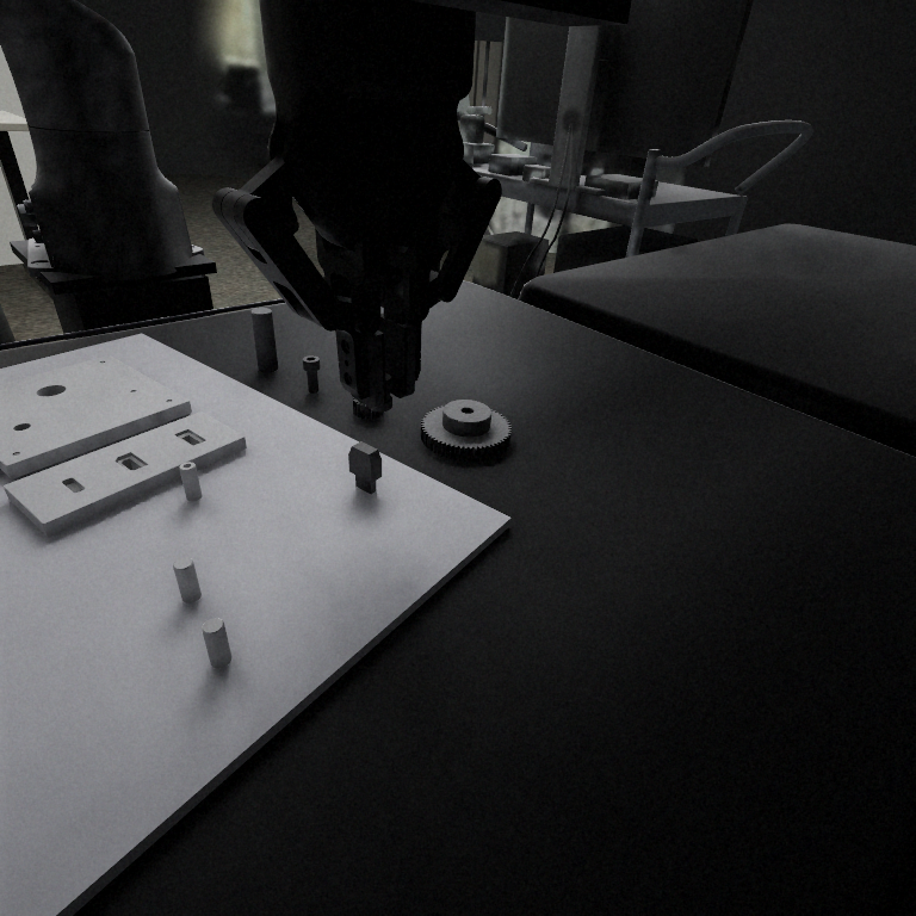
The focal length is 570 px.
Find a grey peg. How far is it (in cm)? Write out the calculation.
Pixel: (266, 323)
Edge pixels: (260, 307), (268, 372)
Apparent span = sqrt((268 - 260)**2 + (372 - 307)**2) = 65 px
Physical span ~ 5.0 cm
Distance = focal length * physical span / apparent span = 570 * 5.0 / 65 = 43.8 cm
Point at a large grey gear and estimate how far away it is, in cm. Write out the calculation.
Pixel: (459, 437)
Edge pixels: (421, 430), (511, 430)
Apparent span = 511 - 421 = 90 px
Physical span ~ 6.1 cm
Distance = focal length * physical span / apparent span = 570 * 6.1 / 90 = 38.6 cm
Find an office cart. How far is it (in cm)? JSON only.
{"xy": [669, 205], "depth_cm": 121.6}
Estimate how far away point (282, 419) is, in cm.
38.9
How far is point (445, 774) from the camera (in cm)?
20.0
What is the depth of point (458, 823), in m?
0.187
